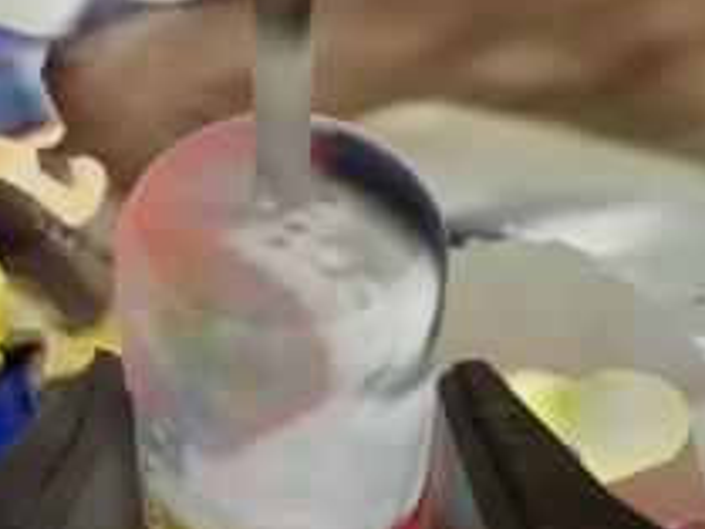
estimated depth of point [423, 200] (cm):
12.4
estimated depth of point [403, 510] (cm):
13.9
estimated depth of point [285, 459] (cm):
12.4
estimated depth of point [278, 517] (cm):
13.0
